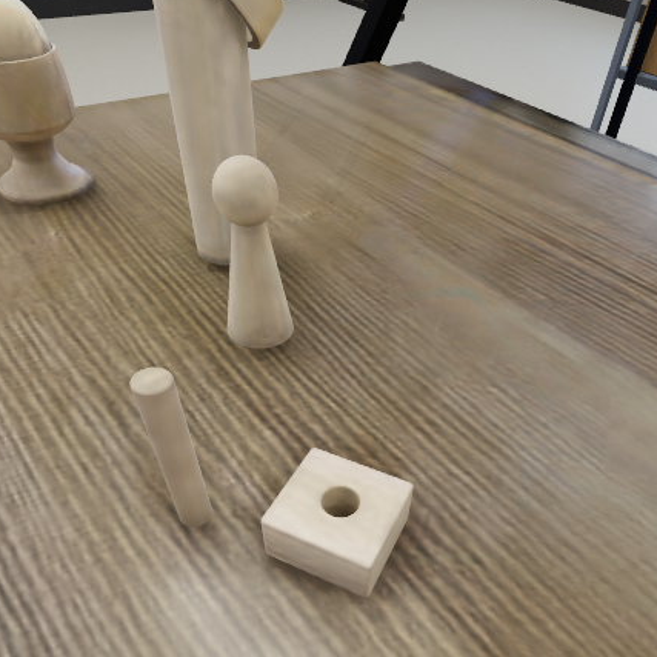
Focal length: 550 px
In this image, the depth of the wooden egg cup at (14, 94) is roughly 27.3 centimetres.
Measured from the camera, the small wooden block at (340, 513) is 14.4 centimetres away.
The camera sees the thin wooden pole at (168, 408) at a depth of 12.1 centimetres.
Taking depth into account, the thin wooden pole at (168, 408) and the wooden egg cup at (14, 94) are 20.7 centimetres apart.
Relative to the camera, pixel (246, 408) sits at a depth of 18.4 centimetres.
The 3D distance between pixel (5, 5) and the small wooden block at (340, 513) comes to 24.7 centimetres.
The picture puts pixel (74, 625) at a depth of 12.1 centimetres.
